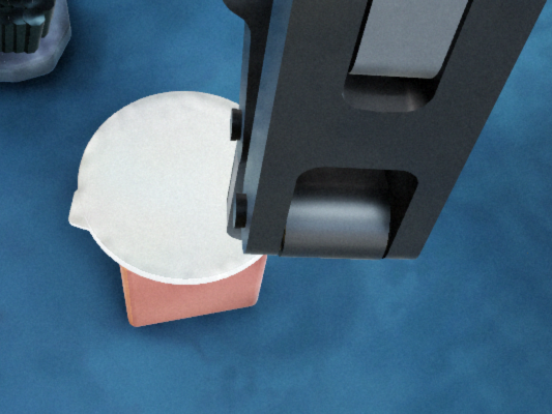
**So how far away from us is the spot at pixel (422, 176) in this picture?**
about 4.3 in

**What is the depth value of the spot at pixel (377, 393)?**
about 10.1 in

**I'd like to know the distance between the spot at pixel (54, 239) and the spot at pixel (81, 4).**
about 3.4 in

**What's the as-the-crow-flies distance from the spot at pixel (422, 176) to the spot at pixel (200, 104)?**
about 5.5 in

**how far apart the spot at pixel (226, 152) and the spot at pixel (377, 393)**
about 3.2 in

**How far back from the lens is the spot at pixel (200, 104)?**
about 9.5 in

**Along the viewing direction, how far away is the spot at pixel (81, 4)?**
about 12.0 in

